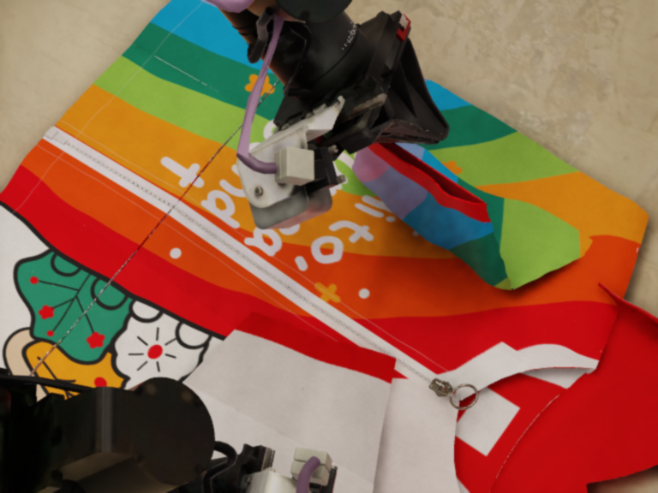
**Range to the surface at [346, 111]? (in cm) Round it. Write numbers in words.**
ninety-six centimetres

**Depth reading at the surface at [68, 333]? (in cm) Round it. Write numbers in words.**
one hundred nine centimetres

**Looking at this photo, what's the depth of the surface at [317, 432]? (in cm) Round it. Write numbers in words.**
one hundred five centimetres

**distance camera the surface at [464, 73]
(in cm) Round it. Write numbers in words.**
one hundred twenty centimetres

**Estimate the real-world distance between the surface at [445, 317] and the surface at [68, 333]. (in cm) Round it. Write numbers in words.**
twenty-five centimetres

